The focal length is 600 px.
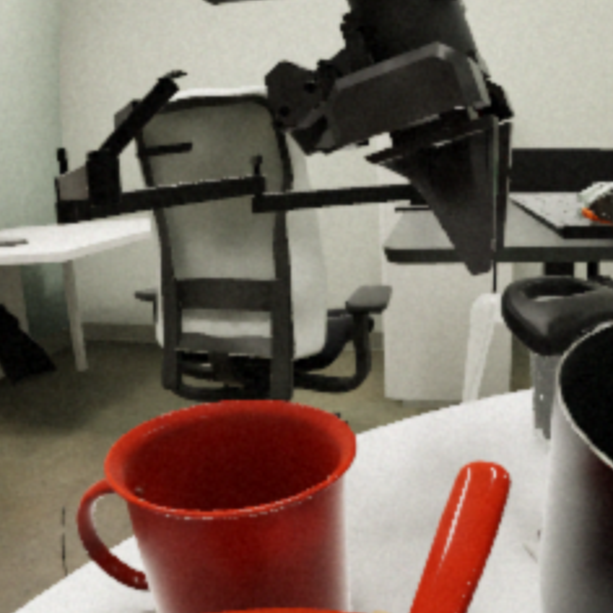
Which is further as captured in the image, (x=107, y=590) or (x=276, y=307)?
(x=276, y=307)

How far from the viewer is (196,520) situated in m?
0.172

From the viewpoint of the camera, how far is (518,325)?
253mm

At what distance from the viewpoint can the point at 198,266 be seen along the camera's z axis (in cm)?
143.1

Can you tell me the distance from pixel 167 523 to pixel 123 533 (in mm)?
1447

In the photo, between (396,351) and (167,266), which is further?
(396,351)

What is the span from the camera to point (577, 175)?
1008 millimetres

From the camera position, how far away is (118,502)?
1607 mm

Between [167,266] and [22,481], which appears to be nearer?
[167,266]

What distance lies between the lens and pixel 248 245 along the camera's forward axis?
1.361 metres

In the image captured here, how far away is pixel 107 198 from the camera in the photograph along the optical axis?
1.202ft

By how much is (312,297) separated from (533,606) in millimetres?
1129

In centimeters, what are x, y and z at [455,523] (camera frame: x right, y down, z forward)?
(3.9, 5.8, 15.1)

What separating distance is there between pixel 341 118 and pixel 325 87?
64mm

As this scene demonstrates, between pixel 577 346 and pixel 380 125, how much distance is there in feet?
0.366

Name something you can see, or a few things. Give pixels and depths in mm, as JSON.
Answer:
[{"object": "red mug", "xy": [216, 494], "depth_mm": 252}]

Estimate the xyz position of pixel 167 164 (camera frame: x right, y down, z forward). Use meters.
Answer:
(-0.324, -0.326, 1.344)

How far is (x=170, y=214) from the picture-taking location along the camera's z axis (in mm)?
1424
